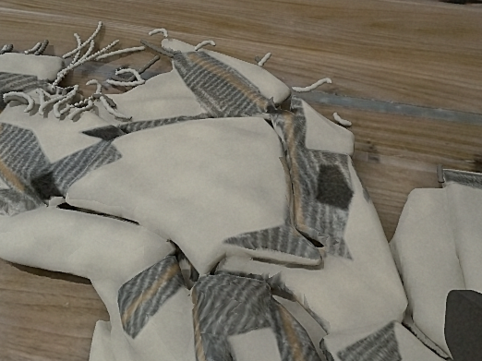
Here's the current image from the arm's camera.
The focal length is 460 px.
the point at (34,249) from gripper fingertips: 30.3 cm
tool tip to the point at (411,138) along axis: 39.2 cm
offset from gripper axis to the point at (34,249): left 15.3 cm / down 8.2 cm
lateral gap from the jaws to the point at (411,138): right 17.7 cm
